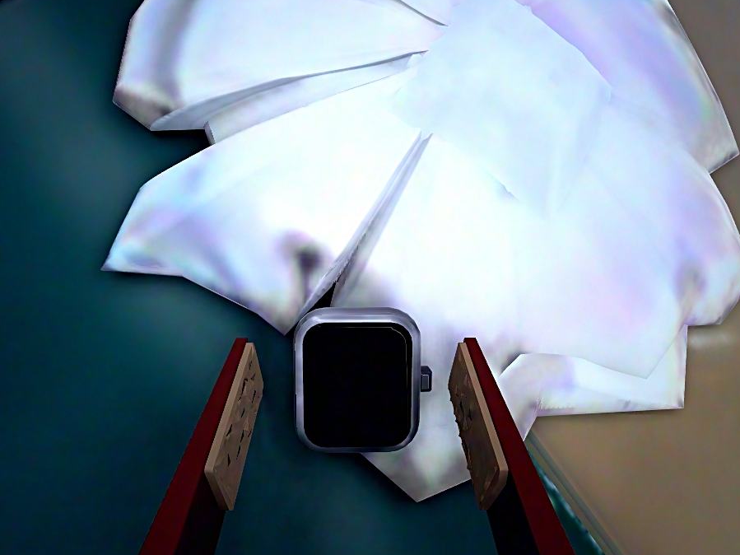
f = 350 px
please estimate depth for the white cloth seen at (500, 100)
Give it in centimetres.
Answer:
12.3 centimetres
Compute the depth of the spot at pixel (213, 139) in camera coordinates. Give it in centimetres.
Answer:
13.5 centimetres
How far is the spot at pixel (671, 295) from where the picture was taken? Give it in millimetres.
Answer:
160 millimetres
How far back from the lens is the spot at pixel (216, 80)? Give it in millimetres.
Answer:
124 millimetres
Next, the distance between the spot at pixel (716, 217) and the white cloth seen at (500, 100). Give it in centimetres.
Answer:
12.5 centimetres
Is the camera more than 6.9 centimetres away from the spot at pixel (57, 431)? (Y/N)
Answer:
Y
